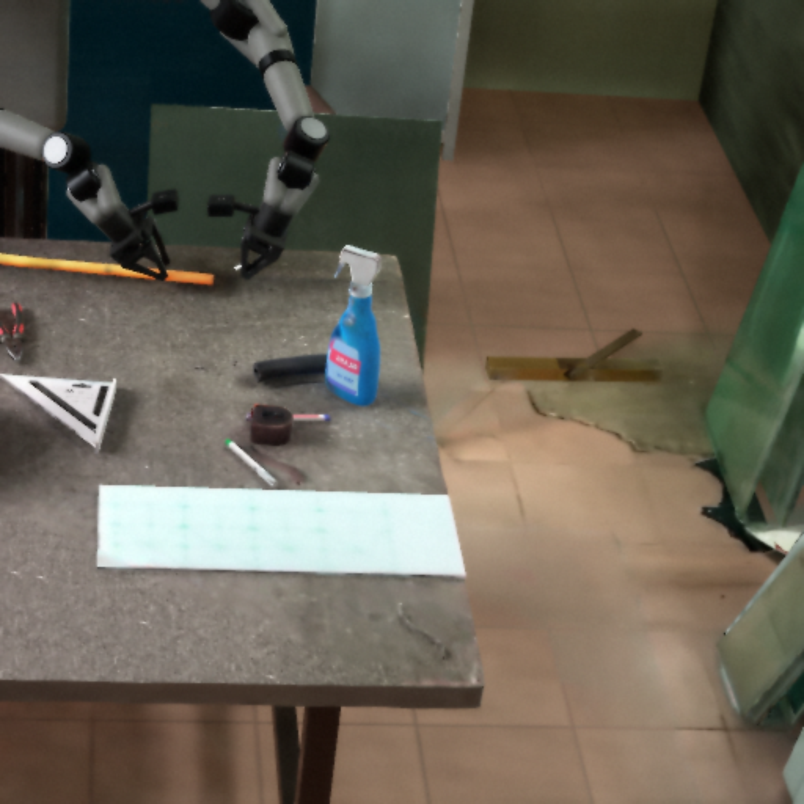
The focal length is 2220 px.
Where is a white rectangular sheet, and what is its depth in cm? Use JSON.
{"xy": [382, 542], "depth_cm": 318.4}
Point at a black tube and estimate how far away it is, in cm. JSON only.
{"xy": [264, 371], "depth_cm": 351.0}
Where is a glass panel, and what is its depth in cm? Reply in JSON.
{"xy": [792, 674], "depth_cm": 404.1}
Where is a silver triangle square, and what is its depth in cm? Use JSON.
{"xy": [80, 402], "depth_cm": 340.3}
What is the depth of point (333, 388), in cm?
351.0
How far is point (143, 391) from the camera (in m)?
3.468
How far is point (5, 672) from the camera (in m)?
2.862
